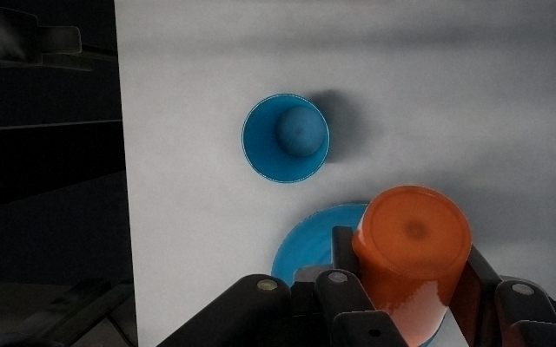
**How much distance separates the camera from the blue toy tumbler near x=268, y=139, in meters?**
Maybe 0.255m.

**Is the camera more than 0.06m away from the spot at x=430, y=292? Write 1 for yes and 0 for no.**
1

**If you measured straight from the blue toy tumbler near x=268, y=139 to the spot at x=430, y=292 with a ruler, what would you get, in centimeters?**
About 14.2cm, straight-line.

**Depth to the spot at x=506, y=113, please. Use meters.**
Approximately 0.247m.

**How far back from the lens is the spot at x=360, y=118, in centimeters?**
Looks like 26.1cm.

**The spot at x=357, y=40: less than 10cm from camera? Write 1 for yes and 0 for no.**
0

